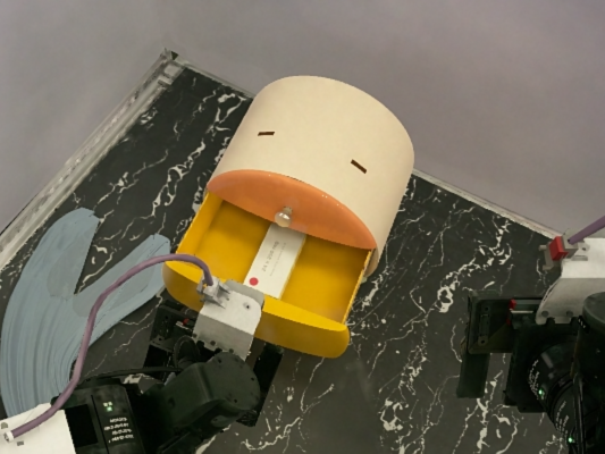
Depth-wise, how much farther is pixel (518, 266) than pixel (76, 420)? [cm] Roughly 51.4cm
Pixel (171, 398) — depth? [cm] Roughly 64.0cm
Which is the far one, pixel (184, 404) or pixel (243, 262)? Pixel (243, 262)
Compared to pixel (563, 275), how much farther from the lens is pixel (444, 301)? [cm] Roughly 51.8cm
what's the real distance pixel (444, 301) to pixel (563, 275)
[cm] Roughly 52.2cm
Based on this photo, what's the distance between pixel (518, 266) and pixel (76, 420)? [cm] Roughly 72.5cm
